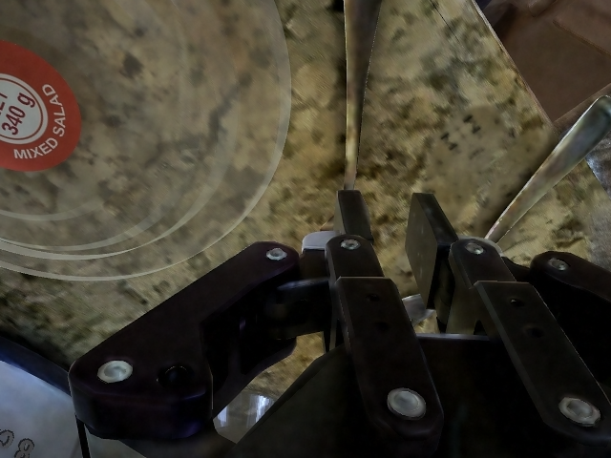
the spot at (28, 105) fingertip range = 14 centimetres
forward distance from the gripper tips along the gripper's axis to the spot at (596, 109) = 9 centimetres
jaw alignment to the spot at (596, 109) = 11 centimetres to the right and 2 centimetres up
